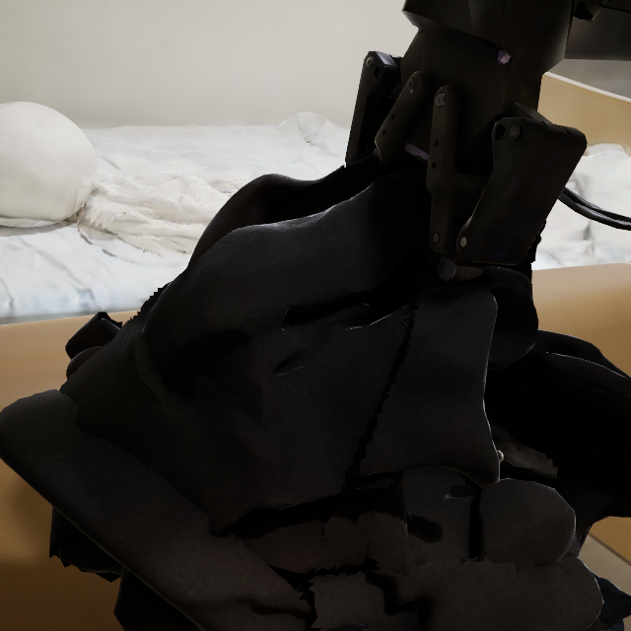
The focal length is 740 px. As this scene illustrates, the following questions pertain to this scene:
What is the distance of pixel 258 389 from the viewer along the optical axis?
0.996 ft

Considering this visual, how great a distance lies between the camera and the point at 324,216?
12.76 inches

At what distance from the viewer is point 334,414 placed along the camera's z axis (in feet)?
0.977

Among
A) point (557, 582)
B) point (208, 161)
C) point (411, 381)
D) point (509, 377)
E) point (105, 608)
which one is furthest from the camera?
point (208, 161)

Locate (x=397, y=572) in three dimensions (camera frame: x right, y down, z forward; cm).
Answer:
(3.4, 10.7, 30.8)

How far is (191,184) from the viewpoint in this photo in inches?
71.44

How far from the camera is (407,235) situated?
0.314 m

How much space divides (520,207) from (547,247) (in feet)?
4.699

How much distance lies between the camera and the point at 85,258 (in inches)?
59.66

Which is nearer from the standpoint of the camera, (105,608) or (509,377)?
(509,377)

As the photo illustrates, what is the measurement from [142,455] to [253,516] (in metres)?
0.062

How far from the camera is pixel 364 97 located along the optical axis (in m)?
0.372

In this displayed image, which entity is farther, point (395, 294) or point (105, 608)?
point (105, 608)

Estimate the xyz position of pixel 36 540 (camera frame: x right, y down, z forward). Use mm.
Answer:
(-273, 221, 722)

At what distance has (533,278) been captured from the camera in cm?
101.6

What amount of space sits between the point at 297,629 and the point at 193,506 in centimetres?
6.6

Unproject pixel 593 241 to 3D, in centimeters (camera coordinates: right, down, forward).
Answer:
(59.0, -15.8, 156.4)

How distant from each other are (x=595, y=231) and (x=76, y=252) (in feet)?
3.595

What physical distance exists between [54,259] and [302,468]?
51.08 inches

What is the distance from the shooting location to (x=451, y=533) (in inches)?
13.00

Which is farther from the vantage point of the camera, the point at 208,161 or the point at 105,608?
the point at 208,161

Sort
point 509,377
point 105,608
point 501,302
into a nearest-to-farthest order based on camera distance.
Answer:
point 501,302 < point 509,377 < point 105,608

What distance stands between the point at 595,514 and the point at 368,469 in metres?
0.174
